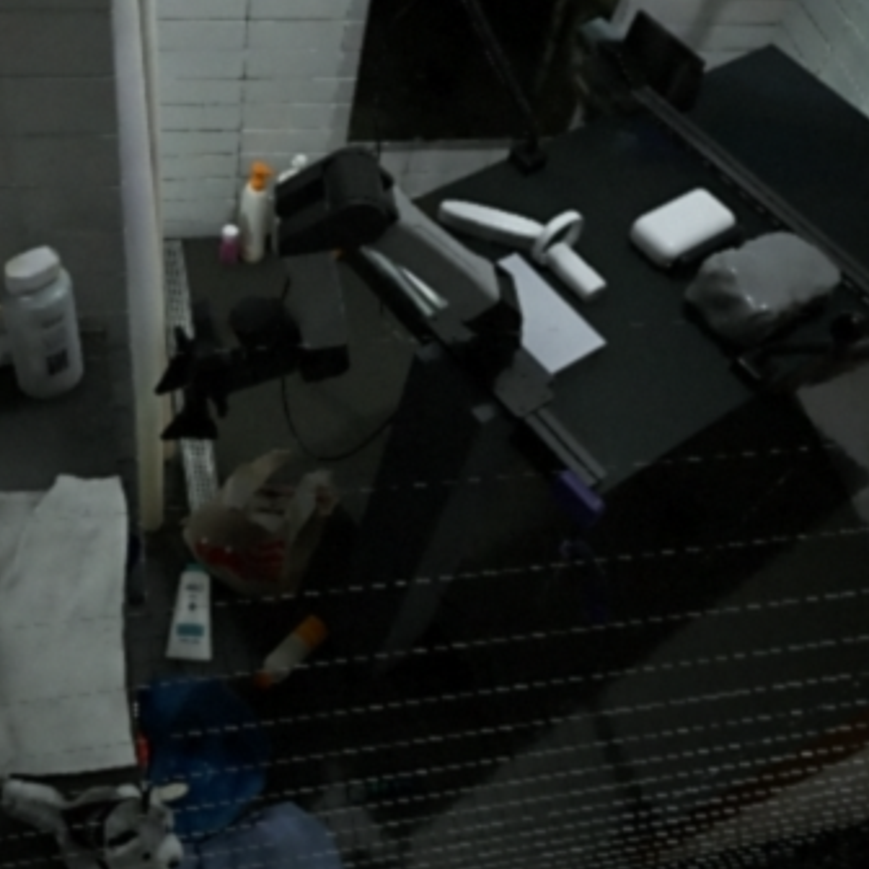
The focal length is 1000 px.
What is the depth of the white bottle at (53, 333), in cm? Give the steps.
True size ≈ 8.4 cm
Endpoints: (10, 342), (77, 329)
Size in pixels = sqrt((77 - 10)^2 + (342 - 329)^2) = 68 px
Distance from the camera = focal length * true size / size in pixels = 1000 * 8.4 / 68 = 123.5 cm
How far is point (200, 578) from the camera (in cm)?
219.2
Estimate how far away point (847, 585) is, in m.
2.46
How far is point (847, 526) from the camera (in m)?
2.55
